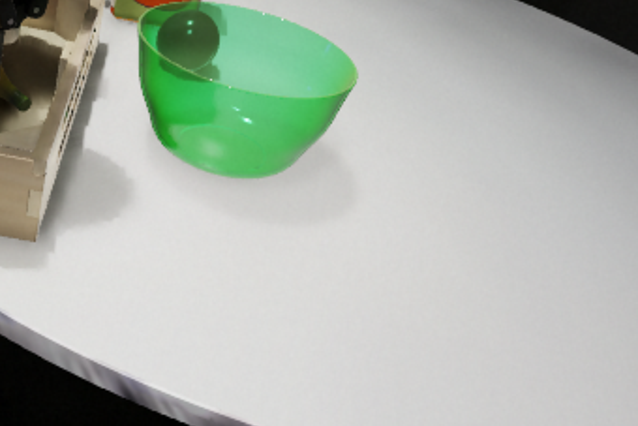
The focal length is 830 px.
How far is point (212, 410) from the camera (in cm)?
38.1
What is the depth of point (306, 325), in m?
0.448
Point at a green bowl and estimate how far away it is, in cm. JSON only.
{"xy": [239, 79], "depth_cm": 63.3}
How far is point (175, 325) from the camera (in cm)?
42.5
